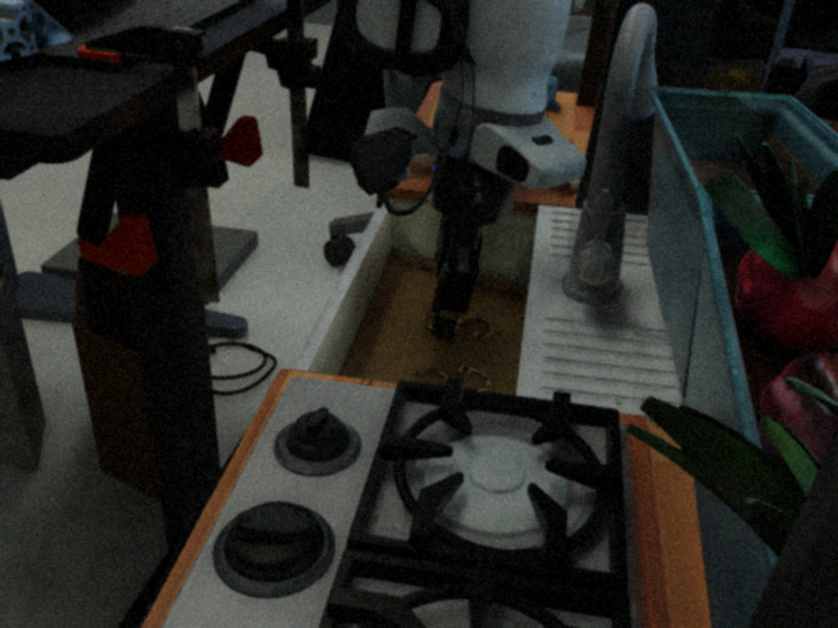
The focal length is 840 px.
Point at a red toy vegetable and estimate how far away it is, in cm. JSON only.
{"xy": [790, 275], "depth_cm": 31.4}
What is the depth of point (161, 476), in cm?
106.7
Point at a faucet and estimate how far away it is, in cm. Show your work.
Position in the image: (602, 264)
Edge pixels: (595, 200), (595, 284)
Size in pixels = 284 - 200 = 84 px
Actual size ≈ 6.3 cm
Depth = focal length * actual size / size in pixels = 840 * 6.3 / 84 = 63.0 cm
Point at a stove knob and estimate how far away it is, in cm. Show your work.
Position in the image: (291, 550)
Edge pixels: (224, 541), (324, 541)
Size in pixels = 324 - 224 = 100 px
Actual size ≈ 4.9 cm
Depth = focal length * actual size / size in pixels = 840 * 4.9 / 100 = 41.2 cm
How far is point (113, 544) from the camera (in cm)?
118.6
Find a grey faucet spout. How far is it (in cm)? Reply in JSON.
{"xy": [610, 151], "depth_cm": 61.6}
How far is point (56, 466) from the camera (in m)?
1.317
